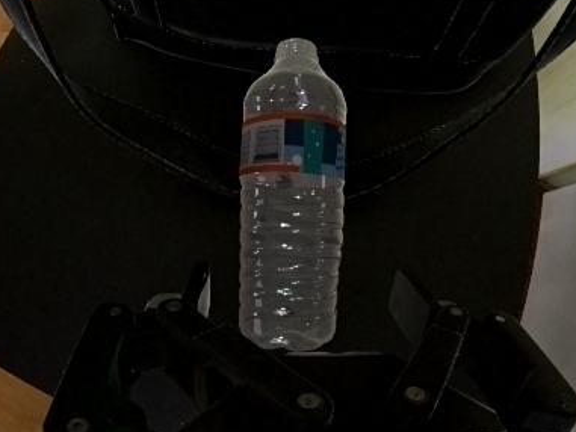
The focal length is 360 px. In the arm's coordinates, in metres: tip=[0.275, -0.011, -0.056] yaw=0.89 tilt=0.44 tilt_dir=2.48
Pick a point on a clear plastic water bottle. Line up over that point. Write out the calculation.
Clear plastic water bottle: pixel (304, 104)
Spot straight below the gripper: (296, 273)
Gap right in the image: about 0.000 m
Gap up in the image: about 0.090 m
Image right, in the arm's axes = (cos(yaw), sin(yaw)) = (cos(0.89), sin(0.89)) = (0.629, 0.777)
Image up, in the arm's axes = (-sin(yaw), cos(yaw)) = (-0.777, 0.629)
Move = gap right * image right + gap up * image up = 0.000 * (0.629, 0.777) + 0.090 * (-0.777, 0.629) = (-0.070, 0.057) m
Target = tip + move = (0.275, -0.011) + (-0.070, 0.057) = (0.205, 0.046) m
Length of the move = sqrt((-0.070)^2 + 0.057^2) = 0.090 m
Lined up before the move (within 0.02 m)? 0.090 >= 0.02, so no
